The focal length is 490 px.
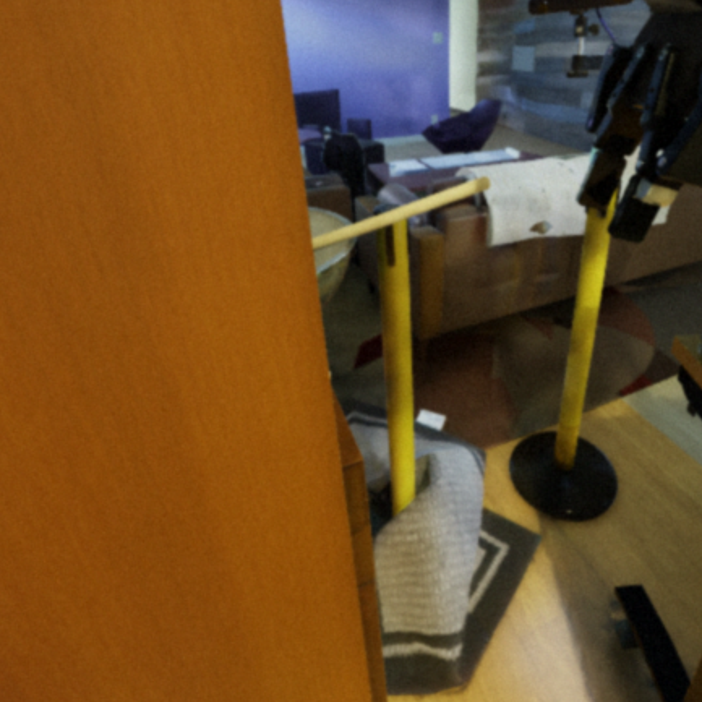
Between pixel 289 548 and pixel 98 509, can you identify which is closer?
pixel 98 509

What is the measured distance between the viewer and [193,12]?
176mm

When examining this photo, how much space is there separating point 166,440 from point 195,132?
152 millimetres

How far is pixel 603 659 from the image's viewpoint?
3.998ft

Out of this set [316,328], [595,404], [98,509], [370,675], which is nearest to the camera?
[316,328]

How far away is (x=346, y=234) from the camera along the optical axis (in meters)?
0.411

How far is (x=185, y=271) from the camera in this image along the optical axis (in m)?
0.231

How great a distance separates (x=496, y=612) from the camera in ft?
4.372

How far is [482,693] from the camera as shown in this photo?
1222 mm

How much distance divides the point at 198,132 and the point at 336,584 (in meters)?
0.311

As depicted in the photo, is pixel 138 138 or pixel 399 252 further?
pixel 399 252

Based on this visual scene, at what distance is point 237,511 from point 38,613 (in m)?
0.101

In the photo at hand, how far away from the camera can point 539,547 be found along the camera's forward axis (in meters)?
1.457

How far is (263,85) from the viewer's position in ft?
0.640

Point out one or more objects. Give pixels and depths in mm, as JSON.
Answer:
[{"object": "barrier post", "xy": [548, 462], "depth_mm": 1606}]

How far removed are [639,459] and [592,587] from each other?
20.30 inches

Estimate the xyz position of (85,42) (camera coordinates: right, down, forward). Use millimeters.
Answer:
(-91, -110, 176)

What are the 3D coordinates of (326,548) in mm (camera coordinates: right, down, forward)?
(-9, 123, 361)
